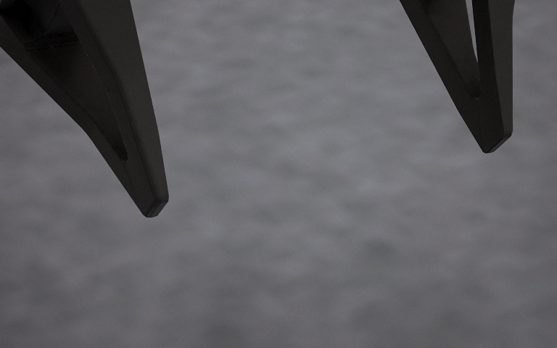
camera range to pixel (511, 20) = 536mm
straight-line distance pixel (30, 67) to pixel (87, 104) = 23mm
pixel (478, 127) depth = 548mm
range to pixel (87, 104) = 519mm
